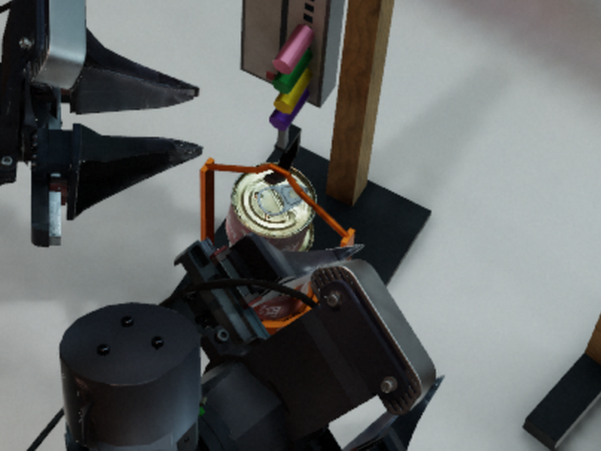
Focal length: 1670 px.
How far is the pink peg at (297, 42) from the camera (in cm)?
86.6
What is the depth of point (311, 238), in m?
1.081
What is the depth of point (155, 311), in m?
0.755
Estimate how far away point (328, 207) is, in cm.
120.1
